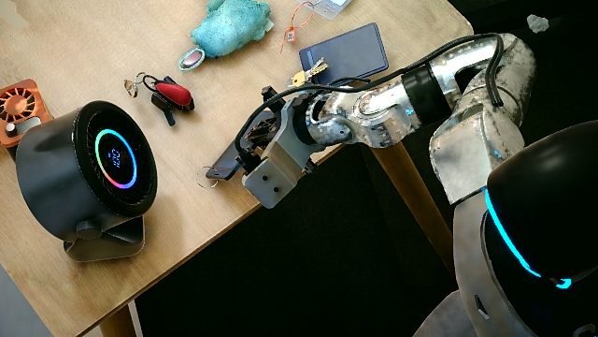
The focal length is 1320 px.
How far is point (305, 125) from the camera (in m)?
1.519
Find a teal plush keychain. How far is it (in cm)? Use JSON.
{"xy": [233, 20], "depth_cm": 172.6}
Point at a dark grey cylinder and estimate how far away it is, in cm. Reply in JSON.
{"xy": [78, 186], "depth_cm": 148.6}
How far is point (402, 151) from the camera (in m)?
2.008
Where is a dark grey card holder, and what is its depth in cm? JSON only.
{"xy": [220, 167], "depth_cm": 163.5}
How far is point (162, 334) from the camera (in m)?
2.381
